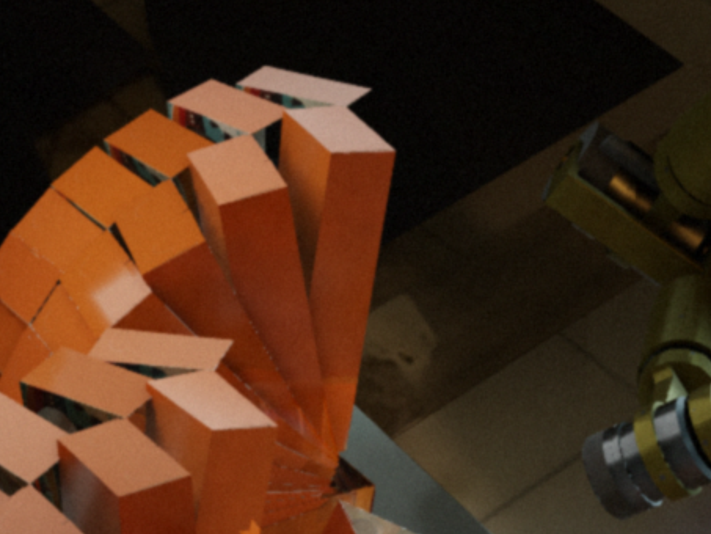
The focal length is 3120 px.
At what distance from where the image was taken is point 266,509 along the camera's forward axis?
7.495ft

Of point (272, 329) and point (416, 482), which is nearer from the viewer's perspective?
point (272, 329)

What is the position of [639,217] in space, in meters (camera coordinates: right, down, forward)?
(0.215, -0.037, 2.363)

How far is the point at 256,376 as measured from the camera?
222.1 centimetres

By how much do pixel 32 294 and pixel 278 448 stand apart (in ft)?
0.689

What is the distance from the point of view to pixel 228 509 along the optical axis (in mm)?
1990

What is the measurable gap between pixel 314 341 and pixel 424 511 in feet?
0.810

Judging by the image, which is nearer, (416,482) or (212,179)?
(212,179)

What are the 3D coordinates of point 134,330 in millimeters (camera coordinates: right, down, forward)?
(-150, 43, 2113)

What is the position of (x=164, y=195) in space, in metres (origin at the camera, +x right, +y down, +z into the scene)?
(-0.136, -0.051, 2.210)

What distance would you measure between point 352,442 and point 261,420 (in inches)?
18.91

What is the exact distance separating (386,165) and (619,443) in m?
0.259

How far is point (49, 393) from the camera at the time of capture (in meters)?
2.046

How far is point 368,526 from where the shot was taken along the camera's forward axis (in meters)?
2.214

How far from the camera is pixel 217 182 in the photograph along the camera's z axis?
2185mm

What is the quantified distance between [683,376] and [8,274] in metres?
0.494

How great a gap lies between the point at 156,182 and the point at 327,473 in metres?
0.249

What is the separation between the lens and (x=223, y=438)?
1969 millimetres

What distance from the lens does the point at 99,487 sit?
1941 millimetres

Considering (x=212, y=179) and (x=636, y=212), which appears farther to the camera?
(x=636, y=212)

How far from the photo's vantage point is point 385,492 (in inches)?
95.72
